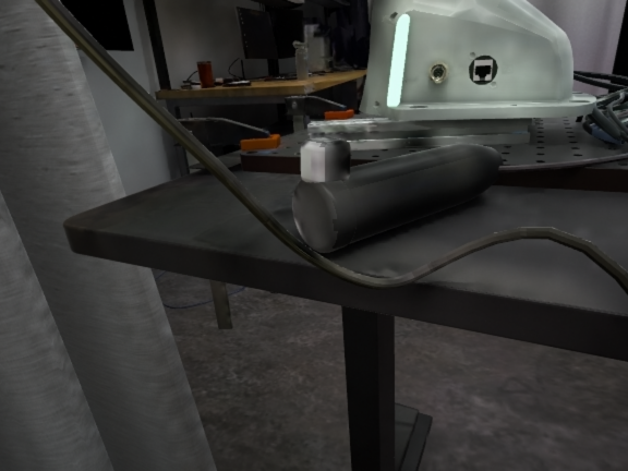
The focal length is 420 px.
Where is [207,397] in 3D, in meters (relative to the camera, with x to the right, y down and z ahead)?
(-0.310, 0.474, 1.236)

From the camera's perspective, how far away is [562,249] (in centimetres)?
20.3

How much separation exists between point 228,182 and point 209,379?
51.07 inches

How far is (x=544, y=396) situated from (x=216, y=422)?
91.2 centimetres

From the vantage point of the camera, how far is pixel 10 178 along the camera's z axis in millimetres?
565

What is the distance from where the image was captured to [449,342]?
4.569 feet

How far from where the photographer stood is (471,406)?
44.68 inches

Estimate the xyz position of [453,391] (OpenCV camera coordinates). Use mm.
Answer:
(400, 450, 1188)

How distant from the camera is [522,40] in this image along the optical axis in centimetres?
33.6

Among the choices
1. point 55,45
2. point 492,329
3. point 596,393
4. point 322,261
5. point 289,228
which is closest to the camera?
point 322,261

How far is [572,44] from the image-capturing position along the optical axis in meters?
1.786

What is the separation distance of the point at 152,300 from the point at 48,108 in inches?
10.44

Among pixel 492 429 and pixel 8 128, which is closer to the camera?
pixel 8 128

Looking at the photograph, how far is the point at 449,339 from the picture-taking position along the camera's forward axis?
1.409 meters

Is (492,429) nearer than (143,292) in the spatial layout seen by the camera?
No

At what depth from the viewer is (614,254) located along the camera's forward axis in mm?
194

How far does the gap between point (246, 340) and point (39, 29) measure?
118.6cm
